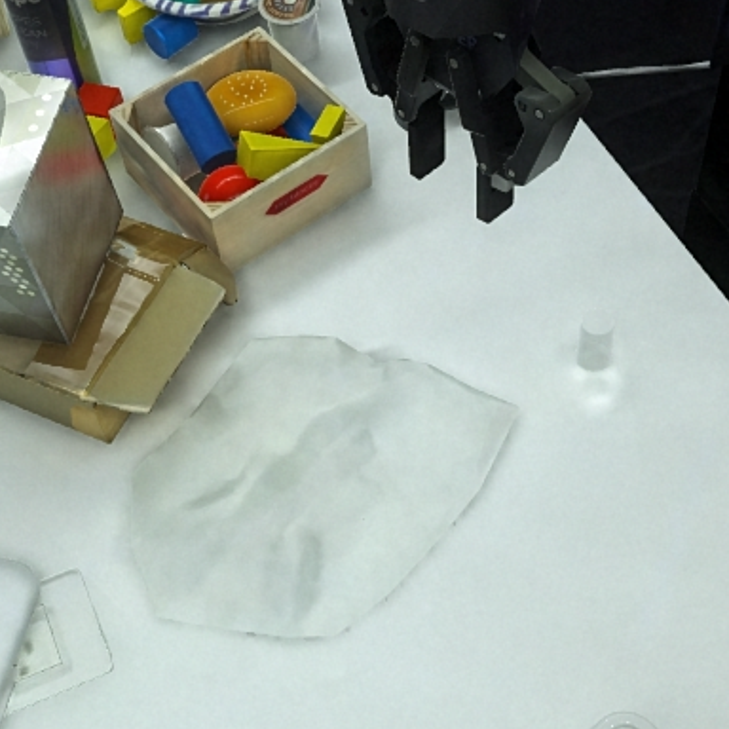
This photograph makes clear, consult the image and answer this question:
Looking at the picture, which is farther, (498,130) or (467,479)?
(467,479)

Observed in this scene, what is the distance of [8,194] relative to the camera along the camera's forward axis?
30.08 inches

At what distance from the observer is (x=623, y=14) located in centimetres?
216.8

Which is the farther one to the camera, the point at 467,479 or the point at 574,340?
the point at 574,340

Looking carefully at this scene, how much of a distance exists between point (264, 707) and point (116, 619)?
106 millimetres

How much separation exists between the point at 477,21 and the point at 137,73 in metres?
0.542

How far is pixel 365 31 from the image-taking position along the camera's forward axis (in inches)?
26.36

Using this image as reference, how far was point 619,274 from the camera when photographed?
932 millimetres

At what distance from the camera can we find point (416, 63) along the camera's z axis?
0.645m

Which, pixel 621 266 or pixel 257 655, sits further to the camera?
pixel 621 266

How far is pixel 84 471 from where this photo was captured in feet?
2.854

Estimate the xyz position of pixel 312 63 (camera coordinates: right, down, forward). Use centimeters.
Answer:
(-4.1, -23.4, 106.8)

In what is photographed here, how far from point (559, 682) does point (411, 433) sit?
185 mm

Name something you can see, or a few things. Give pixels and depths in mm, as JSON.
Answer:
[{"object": "brown cardboard box", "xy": [118, 316], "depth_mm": 874}, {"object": "crumpled sheet", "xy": [369, 439], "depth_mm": 867}, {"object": "spray bottle", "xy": [31, 14], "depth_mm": 970}]

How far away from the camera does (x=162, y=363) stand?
2.808 ft

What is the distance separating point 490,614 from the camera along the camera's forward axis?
31.36 inches

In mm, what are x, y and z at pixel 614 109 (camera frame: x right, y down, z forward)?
(374, -382, 2053)

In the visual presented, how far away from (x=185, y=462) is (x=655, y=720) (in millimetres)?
326
